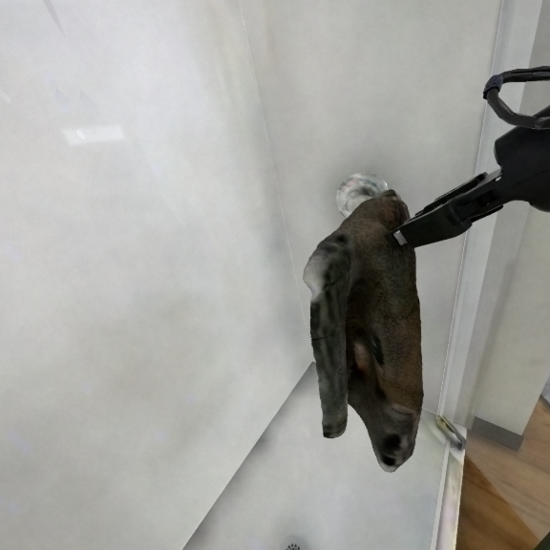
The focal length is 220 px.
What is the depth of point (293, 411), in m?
1.21
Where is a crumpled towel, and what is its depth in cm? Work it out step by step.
Position in the image: (375, 298)
Endpoints: (310, 337), (420, 328)
Apparent span = √((420 − 310)² + (337 − 328)²) = 110 px
True span ≈ 14.5 cm
Distance from the camera = focal length × true span ÷ apparent span = 220 × 14.5 ÷ 110 = 29.0 cm
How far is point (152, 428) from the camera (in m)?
0.71
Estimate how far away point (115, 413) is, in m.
0.63
